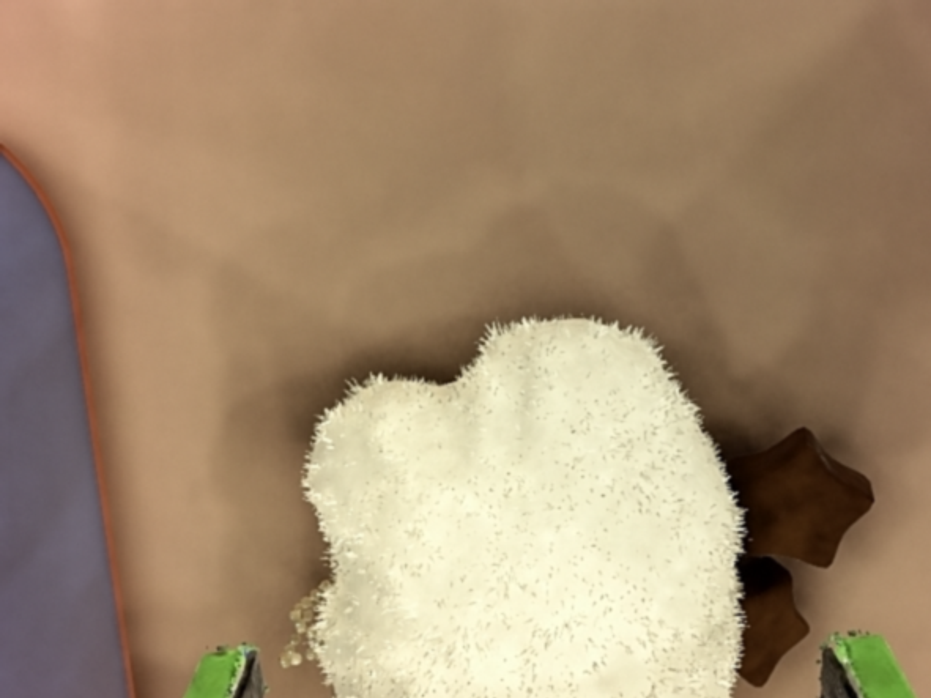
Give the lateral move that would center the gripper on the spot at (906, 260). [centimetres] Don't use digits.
Six centimetres right.
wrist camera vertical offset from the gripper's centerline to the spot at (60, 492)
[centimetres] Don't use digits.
Two centimetres up.
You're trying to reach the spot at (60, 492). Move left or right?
Left.
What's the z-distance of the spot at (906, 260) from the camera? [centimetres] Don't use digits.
Sixteen centimetres.
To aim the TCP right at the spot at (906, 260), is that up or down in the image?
Up.
